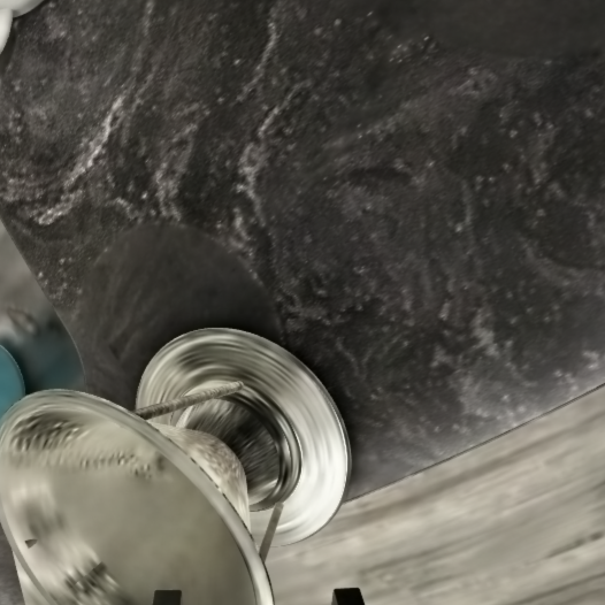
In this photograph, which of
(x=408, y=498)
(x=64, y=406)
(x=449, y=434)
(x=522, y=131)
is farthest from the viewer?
(x=408, y=498)

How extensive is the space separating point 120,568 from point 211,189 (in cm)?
14.6

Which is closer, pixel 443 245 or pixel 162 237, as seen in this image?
pixel 443 245

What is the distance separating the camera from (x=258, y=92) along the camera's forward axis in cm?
18.6

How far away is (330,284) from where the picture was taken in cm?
19.3

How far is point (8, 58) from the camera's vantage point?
22.3 cm

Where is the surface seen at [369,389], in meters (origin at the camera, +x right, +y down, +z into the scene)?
(0.024, 0.031, 0.197)

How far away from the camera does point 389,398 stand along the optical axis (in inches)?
7.66

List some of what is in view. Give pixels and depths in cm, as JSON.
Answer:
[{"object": "coffee dripper", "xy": [189, 512], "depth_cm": 20.2}]

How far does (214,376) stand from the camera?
0.213 metres

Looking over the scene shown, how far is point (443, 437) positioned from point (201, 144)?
0.137 metres

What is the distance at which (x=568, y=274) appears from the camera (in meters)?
0.163

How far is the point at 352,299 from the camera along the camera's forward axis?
19.2 centimetres

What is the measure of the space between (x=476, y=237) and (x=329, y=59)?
75mm

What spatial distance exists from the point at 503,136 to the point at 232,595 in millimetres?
168

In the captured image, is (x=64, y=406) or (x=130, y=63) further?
(x=130, y=63)

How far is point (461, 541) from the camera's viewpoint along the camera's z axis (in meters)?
1.129

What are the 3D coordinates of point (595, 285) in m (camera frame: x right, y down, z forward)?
(0.092, -0.007, 0.160)
